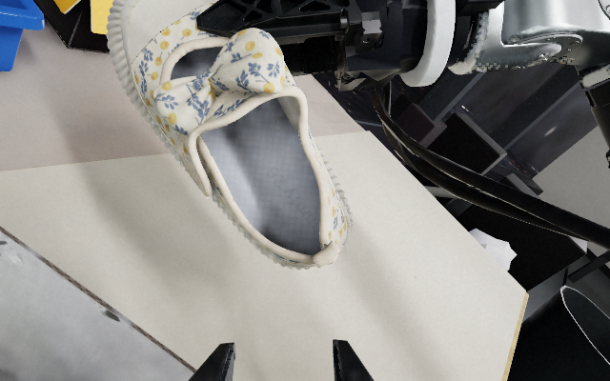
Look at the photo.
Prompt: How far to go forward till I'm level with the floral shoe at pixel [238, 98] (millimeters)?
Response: about 96 mm

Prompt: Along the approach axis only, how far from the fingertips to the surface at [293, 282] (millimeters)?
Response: about 198 mm

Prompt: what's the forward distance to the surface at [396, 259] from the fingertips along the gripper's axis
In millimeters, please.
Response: about 311 mm

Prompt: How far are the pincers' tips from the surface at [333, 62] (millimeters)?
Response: about 190 mm

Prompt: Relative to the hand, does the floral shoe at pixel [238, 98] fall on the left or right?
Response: left

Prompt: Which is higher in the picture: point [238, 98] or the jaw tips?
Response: point [238, 98]

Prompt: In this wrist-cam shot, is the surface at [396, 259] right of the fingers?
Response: yes

